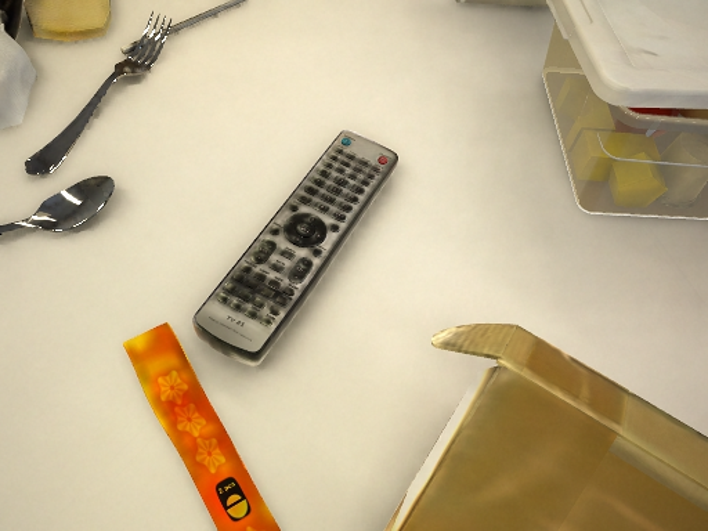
point 624,64 z distance from camera ... 441 millimeters.
distance from the metal spoon located at 75,209 to the remote located at 280,249 ... 150 millimeters.
camera range to point 56,140 ... 510 millimeters.
camera range to the remote located at 280,249 ... 454 millimeters.
depth reading for the orange strip located at 195,418 ... 402 millimeters.
line length point 430,479 to the orange strip located at 195,418 ... 154 millimeters.
camera range to the metal spoon located at 75,209 ... 477 millimeters.
point 520,343 depth value ... 334 millimeters.
